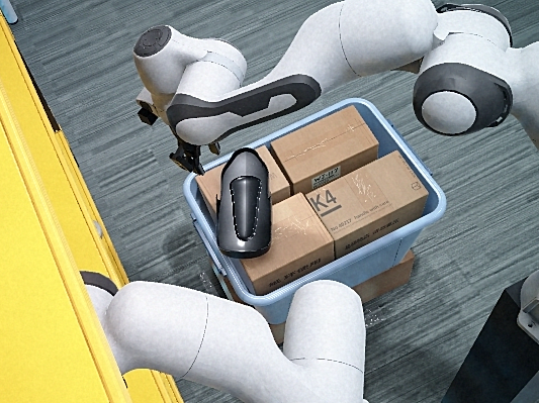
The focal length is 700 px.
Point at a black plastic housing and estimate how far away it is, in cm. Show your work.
Pixel: (238, 176)
Edges: (216, 203), (271, 203)
Size in the image = 271 − 216 = 55 px
Real size ≈ 14.3 cm
Distance = focal length × real size / size in the image = 700 × 14.3 / 55 = 182.0 cm
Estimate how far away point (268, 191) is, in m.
1.790
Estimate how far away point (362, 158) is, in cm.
187.6
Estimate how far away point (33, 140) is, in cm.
171.9
